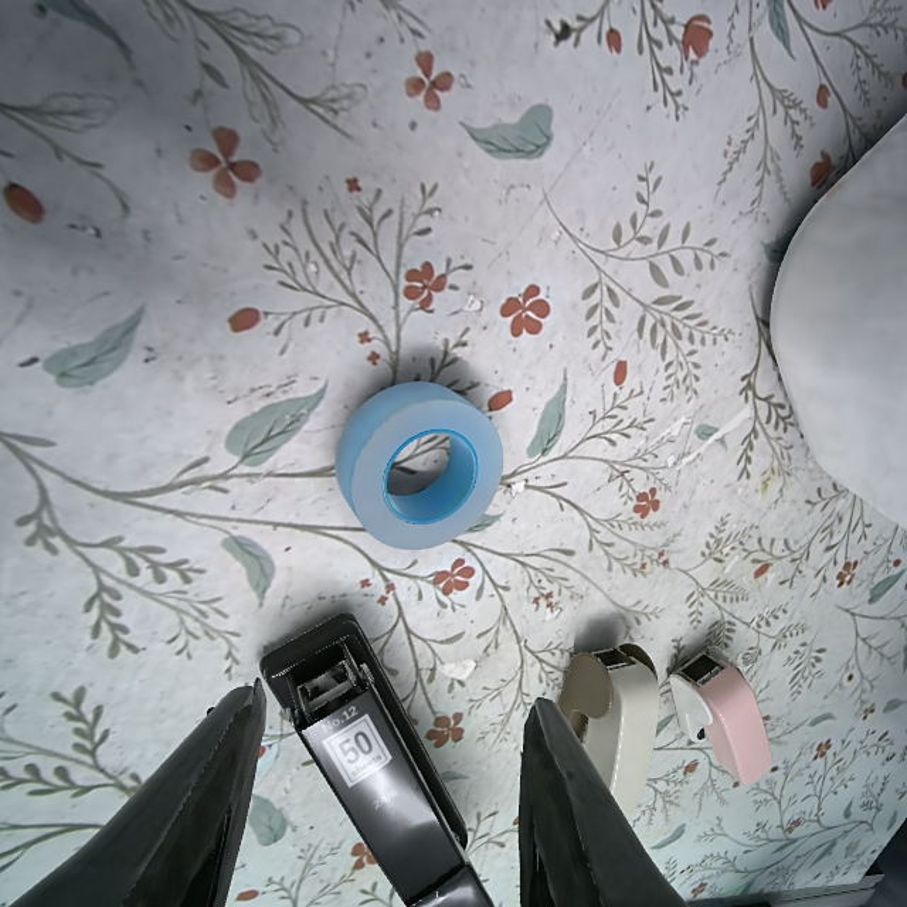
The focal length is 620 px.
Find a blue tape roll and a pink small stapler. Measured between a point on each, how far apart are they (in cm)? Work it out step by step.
Blue tape roll: at (458, 485), depth ≈ 19.4 cm
Pink small stapler: at (722, 695), depth ≈ 28.6 cm
Offset across the image ≈ 15.9 cm
Depth offset = 28.6 − 19.4 = 9.2 cm
Total distance = √(offset across the image² + depth offset²) = √(15.9² + 9.2²) = 18.4 cm
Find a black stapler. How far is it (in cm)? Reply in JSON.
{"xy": [366, 758], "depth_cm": 18.5}
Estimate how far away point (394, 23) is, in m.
0.15
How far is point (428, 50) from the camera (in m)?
0.15
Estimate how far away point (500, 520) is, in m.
0.22
